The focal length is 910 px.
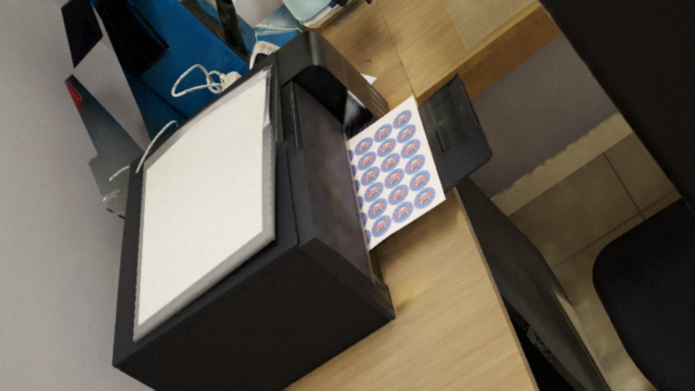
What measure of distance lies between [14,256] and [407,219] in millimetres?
500

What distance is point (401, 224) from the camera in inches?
42.08

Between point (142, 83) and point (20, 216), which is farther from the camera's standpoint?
point (142, 83)

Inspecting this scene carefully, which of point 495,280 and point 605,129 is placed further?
point 605,129

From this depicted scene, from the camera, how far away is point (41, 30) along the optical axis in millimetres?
1571

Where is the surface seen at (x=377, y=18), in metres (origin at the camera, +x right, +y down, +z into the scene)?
(0.049, -0.288, 1.487)

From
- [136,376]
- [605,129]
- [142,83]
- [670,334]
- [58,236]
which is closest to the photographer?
[136,376]

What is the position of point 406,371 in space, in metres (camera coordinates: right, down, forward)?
(0.065, 0.192, 0.997)

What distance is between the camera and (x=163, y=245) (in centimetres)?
110.6

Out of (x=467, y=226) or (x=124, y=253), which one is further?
(x=124, y=253)

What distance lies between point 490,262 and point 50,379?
735mm

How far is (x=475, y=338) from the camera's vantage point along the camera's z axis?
962 mm

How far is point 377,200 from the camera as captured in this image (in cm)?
112.4

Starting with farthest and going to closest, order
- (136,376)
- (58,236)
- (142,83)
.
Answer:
(142,83) → (58,236) → (136,376)

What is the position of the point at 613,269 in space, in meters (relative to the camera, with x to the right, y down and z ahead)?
(0.452, 0.126, 1.555)

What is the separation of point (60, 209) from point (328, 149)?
426mm

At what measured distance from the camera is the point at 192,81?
5.000 ft

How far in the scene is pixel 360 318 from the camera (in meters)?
1.046

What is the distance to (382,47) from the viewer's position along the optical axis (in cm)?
142.5

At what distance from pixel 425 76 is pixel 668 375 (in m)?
0.581

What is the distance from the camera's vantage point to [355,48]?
1.478m

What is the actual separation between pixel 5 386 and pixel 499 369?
0.538 meters

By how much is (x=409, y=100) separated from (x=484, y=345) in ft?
1.265
